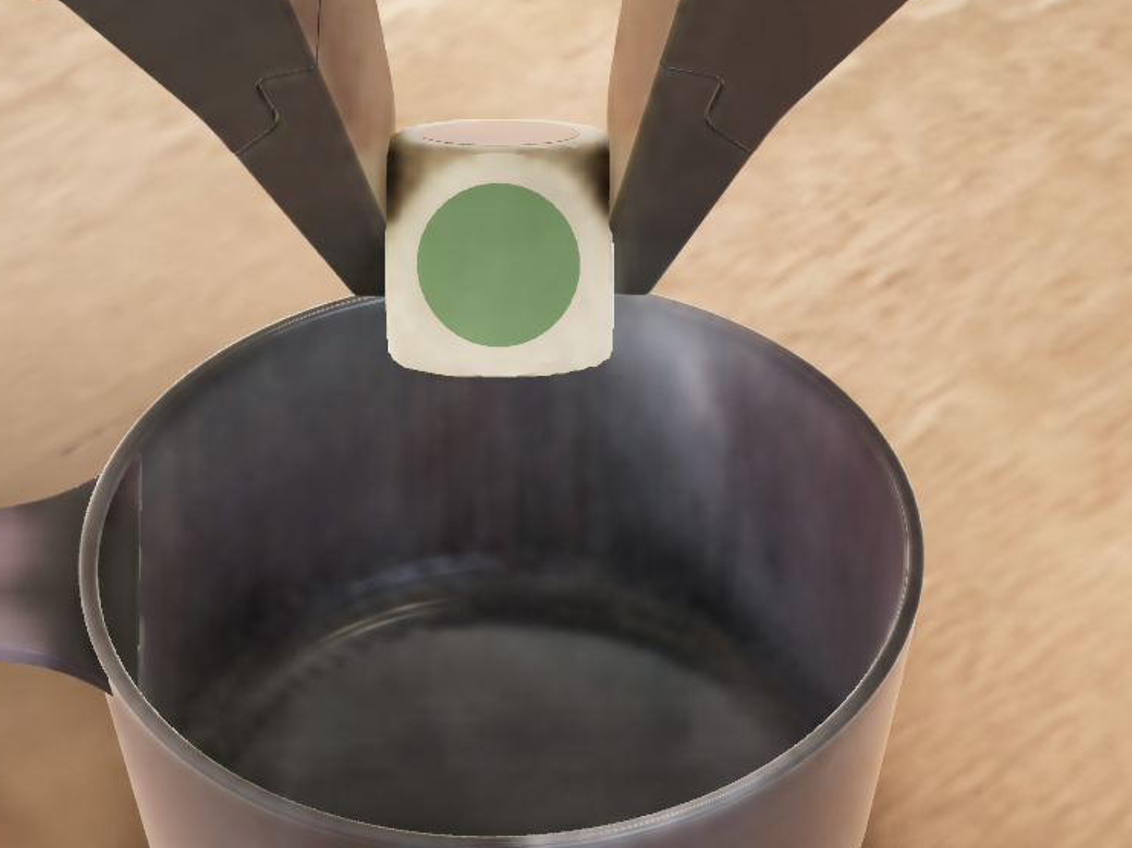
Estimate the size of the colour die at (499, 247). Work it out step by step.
True span ≈ 2.1 cm
Opposite edges: (385, 247), (612, 247)
Apparent span = 612 - 385 = 227 px
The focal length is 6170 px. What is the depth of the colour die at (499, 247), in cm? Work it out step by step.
Distance from the camera = focal length * true span / apparent span = 6170 * 2.1 / 227 = 57.1 cm
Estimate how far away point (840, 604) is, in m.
0.634
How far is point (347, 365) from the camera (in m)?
0.643
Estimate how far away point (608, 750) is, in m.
0.643
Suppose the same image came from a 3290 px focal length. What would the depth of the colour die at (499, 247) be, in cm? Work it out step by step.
Distance from the camera = focal length * true span / apparent span = 3290 * 2.1 / 227 = 30.4 cm
